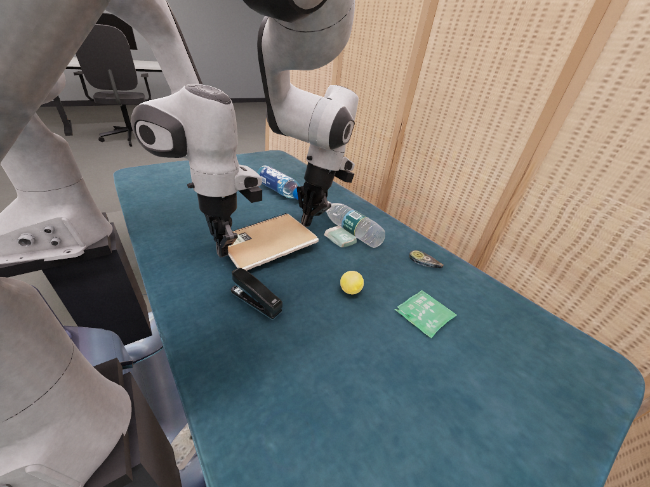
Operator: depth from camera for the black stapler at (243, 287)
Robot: 55.7cm
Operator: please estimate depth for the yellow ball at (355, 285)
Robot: 59.6cm
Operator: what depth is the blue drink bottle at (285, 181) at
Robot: 94.0cm
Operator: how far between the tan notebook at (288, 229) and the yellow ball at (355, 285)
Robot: 26.3cm
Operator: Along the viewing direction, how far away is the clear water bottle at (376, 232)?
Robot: 74.0cm
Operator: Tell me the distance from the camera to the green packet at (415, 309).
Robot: 59.6cm
